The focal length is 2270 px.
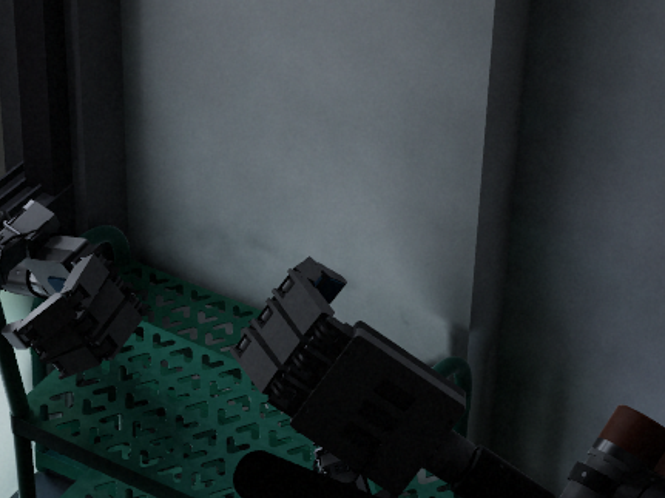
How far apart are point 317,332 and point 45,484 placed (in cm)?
116.7

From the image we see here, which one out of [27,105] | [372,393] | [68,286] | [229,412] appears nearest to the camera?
[372,393]

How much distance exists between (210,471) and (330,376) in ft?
1.655

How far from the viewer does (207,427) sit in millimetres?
2410

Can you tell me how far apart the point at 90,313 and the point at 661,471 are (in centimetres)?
66.4

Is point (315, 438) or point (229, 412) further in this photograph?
point (229, 412)

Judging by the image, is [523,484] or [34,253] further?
[34,253]

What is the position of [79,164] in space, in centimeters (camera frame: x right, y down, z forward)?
(-31.9, -10.7, 286.8)

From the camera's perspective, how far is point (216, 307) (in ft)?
9.581

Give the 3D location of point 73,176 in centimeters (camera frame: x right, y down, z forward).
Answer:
(-32.8, -9.2, 288.6)

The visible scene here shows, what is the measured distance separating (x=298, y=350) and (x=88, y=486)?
770 millimetres

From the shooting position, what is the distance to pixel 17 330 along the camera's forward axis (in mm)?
2270

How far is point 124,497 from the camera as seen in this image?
101.84 inches

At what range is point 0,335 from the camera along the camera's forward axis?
7.586 feet

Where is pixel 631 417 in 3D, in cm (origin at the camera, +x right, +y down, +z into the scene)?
(25.4, 14.3, 192.5)

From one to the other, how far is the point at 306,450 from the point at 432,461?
808mm

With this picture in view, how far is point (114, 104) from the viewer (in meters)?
2.876

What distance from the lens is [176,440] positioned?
2393mm

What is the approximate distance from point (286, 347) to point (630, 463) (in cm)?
30.6

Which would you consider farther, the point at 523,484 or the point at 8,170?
the point at 8,170

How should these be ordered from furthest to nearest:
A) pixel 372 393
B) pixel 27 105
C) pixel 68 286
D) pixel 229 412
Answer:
1. pixel 27 105
2. pixel 229 412
3. pixel 68 286
4. pixel 372 393

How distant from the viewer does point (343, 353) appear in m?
1.877

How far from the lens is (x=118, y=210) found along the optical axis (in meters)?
2.974
